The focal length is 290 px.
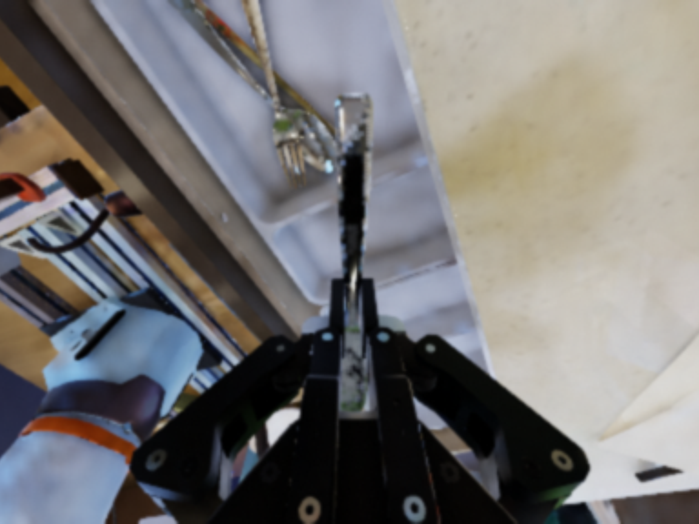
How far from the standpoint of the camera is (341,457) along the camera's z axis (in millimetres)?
84

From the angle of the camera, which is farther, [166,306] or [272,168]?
[166,306]

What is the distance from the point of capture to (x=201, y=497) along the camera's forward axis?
79mm

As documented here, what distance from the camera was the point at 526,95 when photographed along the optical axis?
0.463 ft

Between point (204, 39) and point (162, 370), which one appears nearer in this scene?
point (204, 39)

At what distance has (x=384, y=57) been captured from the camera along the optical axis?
0.263 meters

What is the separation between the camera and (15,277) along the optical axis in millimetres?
397

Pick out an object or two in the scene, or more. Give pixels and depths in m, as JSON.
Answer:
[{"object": "silver fork", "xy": [283, 137], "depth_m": 0.292}, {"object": "wooden chopstick", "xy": [239, 40], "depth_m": 0.249}]

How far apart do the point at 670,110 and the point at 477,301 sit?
0.460 ft

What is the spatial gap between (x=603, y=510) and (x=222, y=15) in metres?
1.135

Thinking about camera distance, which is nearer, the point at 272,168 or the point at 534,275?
the point at 534,275

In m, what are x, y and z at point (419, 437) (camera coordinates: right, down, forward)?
(0.020, 0.050, 0.083)

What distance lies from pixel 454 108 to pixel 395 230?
22.4 centimetres

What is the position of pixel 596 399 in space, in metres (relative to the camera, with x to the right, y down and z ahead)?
(0.244, 0.136, 0.292)

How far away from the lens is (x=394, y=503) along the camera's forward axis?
0.070 m

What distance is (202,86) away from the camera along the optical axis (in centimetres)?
27.0

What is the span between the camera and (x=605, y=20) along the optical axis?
0.411ft

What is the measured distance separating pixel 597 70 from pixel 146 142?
11.08 inches
